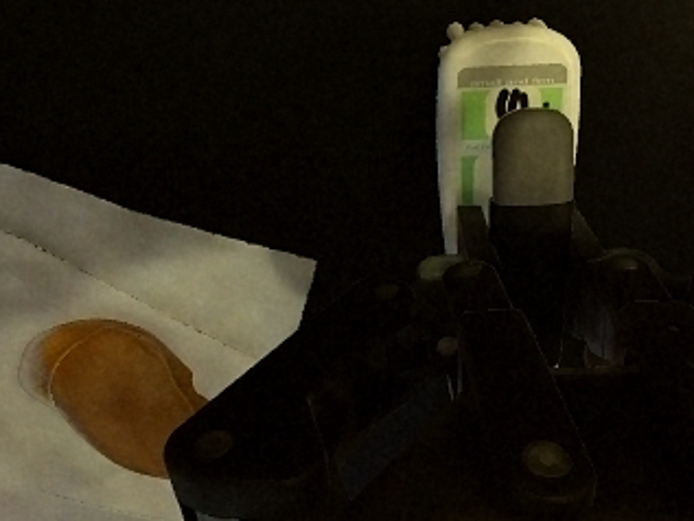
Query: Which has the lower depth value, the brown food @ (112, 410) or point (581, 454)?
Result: Point (581, 454)
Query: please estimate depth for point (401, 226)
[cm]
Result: 23.5 cm
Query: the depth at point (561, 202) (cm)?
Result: 13.5 cm
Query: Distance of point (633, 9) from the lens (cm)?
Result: 19.0 cm
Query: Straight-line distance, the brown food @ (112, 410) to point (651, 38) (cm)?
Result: 25.4 cm
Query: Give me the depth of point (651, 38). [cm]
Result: 19.4 cm
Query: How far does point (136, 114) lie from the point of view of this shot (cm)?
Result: 22.2 cm
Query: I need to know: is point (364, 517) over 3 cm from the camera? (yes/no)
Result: Yes
